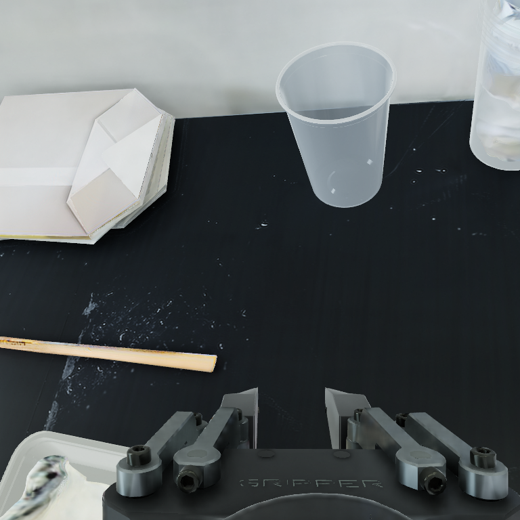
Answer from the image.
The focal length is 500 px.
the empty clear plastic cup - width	74mm.
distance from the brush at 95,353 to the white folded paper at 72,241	110mm.
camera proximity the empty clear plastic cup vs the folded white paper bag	The empty clear plastic cup.
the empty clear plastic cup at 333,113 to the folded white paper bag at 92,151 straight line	232mm.
